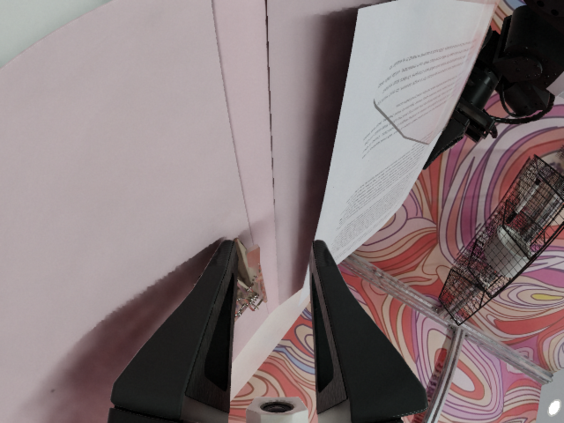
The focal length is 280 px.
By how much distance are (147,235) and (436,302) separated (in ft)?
2.81

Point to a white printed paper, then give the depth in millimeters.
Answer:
(367, 157), 161 millimeters

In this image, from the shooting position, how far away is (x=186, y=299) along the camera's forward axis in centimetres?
8.0

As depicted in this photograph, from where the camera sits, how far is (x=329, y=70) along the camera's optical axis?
95 millimetres

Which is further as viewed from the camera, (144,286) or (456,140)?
(456,140)

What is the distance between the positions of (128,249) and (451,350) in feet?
2.77

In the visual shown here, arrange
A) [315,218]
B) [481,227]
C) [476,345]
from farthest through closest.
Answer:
1. [476,345]
2. [481,227]
3. [315,218]

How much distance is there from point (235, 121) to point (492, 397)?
0.98 metres

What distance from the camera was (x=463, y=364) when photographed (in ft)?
2.04

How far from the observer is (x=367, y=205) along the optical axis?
241 mm

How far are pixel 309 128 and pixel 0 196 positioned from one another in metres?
0.11

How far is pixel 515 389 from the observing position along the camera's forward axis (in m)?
0.55

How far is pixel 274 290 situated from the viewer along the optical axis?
24.7 cm

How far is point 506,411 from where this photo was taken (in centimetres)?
50.3

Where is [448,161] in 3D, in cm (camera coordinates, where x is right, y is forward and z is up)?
(34.7, 51.3, 10.4)

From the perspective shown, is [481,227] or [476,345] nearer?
[481,227]

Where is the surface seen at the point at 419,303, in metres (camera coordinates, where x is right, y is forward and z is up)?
(0.397, 0.720, -0.267)

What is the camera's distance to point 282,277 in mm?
235
